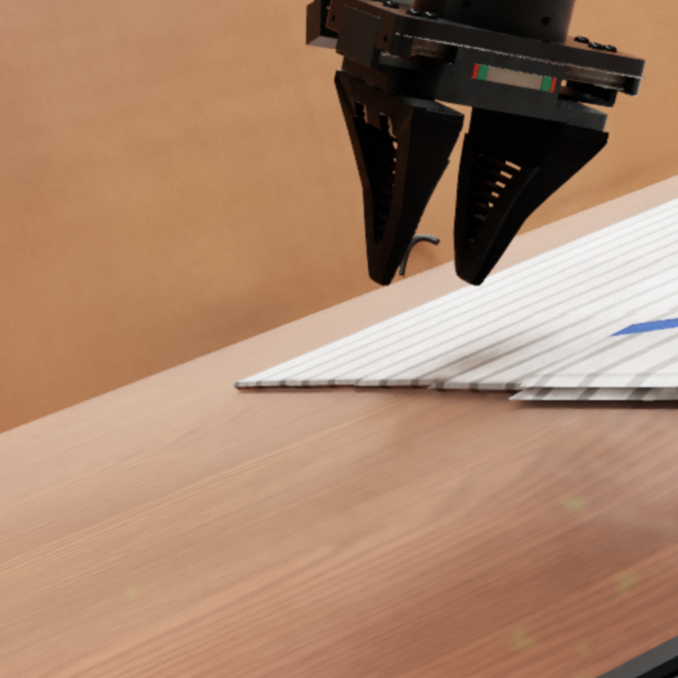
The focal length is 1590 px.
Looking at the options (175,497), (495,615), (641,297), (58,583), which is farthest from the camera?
(641,297)

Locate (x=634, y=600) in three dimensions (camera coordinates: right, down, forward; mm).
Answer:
(62, 55, 334)

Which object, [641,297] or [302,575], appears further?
[641,297]

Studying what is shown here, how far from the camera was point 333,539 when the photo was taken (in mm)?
460

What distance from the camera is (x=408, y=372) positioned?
2.184ft

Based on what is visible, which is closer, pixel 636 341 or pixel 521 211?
pixel 636 341

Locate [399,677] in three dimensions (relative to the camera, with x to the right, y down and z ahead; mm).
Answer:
(13, 71, 334)

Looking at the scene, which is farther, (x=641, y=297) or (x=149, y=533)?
(x=641, y=297)

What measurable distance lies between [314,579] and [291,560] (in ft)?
0.09

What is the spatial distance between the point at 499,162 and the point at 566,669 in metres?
0.33

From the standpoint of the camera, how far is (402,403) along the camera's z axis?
63.1 cm

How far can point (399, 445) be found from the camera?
556mm

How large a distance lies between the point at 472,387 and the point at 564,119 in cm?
10.5

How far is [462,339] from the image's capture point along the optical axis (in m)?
0.70

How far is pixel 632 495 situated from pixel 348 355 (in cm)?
36.6

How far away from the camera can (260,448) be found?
0.64 metres

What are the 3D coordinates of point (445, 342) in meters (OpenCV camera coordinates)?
(0.047, 0.002, 0.708)

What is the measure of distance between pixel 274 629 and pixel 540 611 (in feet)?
0.26

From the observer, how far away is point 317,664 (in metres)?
0.36

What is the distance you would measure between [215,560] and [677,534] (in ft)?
0.54

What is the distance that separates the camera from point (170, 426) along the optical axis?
765 mm

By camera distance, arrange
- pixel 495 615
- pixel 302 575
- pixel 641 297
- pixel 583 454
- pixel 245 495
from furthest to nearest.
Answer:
pixel 641 297
pixel 245 495
pixel 583 454
pixel 302 575
pixel 495 615

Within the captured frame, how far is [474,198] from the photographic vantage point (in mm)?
616
